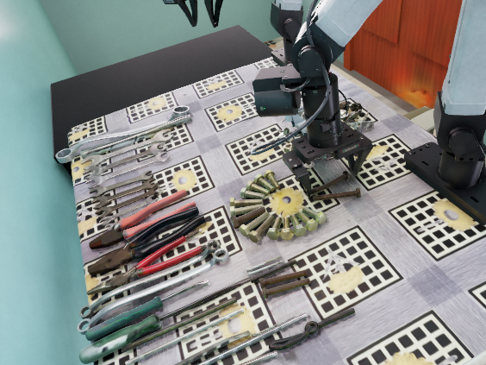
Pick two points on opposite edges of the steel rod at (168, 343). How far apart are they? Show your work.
Real span ≈ 17.1 cm
Edge pixels: (125, 364), (243, 309)
Span in pixels = √((243 - 125)² + (364 - 309)²) = 130 px
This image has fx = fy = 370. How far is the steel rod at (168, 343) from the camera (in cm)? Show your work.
Depth = focal length · real span / span in pixels = 370 · 17.1 / 130 = 48.7 cm
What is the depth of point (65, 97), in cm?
132.6
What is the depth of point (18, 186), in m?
0.75
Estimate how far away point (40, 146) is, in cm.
100.8
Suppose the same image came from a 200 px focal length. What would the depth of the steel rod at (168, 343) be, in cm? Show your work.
Depth = focal length · real span / span in pixels = 200 · 17.1 / 130 = 26.3 cm
